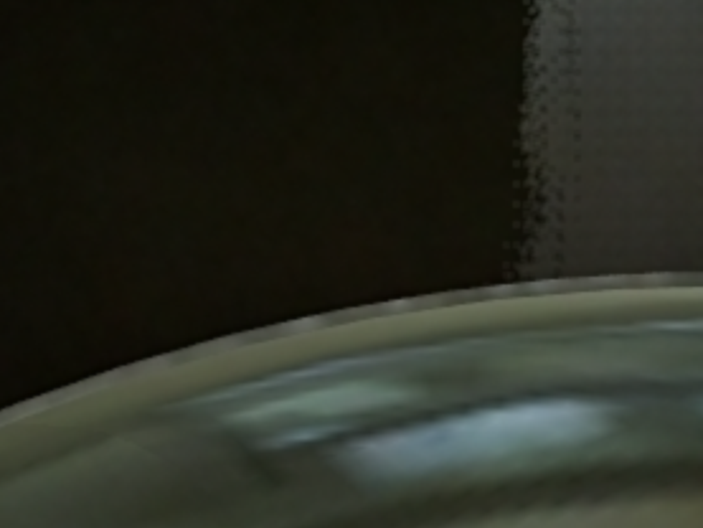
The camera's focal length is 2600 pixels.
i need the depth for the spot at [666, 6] approx. 41 centimetres
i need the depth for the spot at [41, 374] approx. 34 centimetres
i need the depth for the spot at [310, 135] approx. 38 centimetres
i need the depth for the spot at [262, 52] approx. 40 centimetres
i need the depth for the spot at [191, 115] approx. 39 centimetres
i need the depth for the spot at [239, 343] approx. 31 centimetres
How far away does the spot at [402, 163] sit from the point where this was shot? approx. 38 centimetres
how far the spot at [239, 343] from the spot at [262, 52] approx. 10 centimetres
